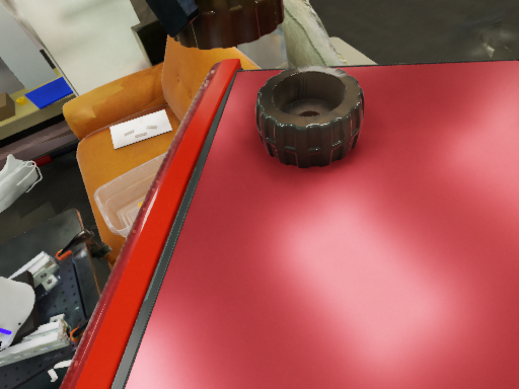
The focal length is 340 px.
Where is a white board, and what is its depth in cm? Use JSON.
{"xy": [116, 131], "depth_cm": 174.8}
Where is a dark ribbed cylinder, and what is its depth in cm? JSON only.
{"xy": [318, 95], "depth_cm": 20.4}
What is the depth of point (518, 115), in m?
0.192
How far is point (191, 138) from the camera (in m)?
0.214
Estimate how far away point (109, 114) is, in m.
1.817
